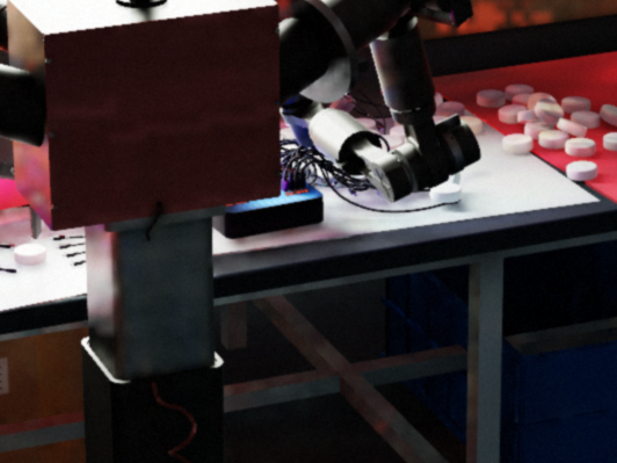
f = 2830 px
what depth is the disc seen at [512, 117] at
The disc seen at [512, 117] lies at roughly 4.77 m from the camera.
Depth estimate for point [345, 159], please.
The z-distance from the camera to point [345, 159] is 4.19 m.
How distant is the disc seen at [512, 117] from point [563, 425]?
Measured in 3D, the distance from point [563, 425] to the disc seen at [512, 117] is 0.61 m.
How far is point [282, 277] located from point [586, 46]?
The real-world distance between point [282, 277] and point [586, 46] is approximately 1.15 m.
From this vantage point, how far off is point [58, 229]?
The range from the camera to point [58, 229] is 3.61 m.
the camera and point [539, 457] less than 3 m apart?
Nope
Give me the range from the camera to point [563, 425].
Point [563, 425] lies at roughly 5.04 m from the camera.
In terms of depth, which comes first from the camera: point [451, 55] or point [282, 277]?
In the depth comparison of point [451, 55] and point [282, 277], the closer one is point [282, 277].
